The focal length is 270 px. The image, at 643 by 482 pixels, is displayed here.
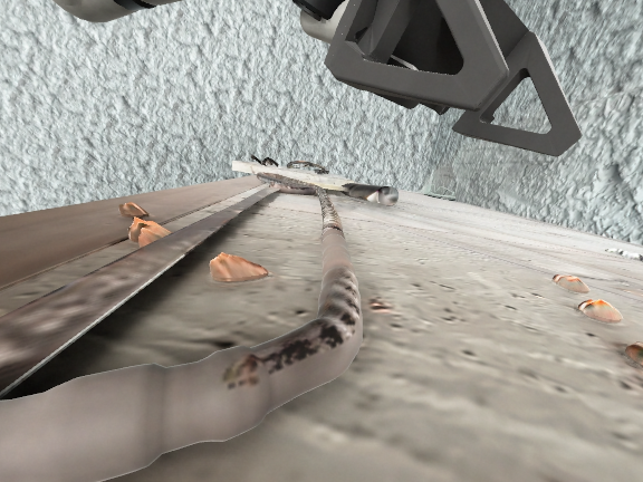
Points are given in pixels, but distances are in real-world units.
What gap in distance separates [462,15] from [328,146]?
3.830ft

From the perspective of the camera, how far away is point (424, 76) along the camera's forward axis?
0.354 feet

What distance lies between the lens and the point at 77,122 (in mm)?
1071

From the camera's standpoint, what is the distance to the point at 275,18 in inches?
41.56

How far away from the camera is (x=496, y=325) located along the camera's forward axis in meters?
0.076

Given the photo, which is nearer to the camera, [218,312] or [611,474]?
[611,474]

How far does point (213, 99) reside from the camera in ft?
3.627

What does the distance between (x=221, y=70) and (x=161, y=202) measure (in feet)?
3.765

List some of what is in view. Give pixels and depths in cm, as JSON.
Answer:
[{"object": "long thin metal rod", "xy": [143, 424], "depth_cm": 2.8}]

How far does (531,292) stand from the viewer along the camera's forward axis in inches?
4.27

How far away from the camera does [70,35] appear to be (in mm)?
998

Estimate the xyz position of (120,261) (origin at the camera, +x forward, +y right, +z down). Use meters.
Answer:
(0.069, -0.049, 0.005)

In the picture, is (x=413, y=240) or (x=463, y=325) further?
(x=413, y=240)

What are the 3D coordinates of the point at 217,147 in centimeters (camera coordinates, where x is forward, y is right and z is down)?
(115.5, -42.7, -38.6)

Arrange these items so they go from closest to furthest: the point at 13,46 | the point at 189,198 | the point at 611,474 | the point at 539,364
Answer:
the point at 611,474 → the point at 539,364 → the point at 189,198 → the point at 13,46

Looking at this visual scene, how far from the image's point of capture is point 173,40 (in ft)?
3.403

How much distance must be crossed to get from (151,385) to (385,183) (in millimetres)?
1339

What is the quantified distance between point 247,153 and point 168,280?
1195 mm
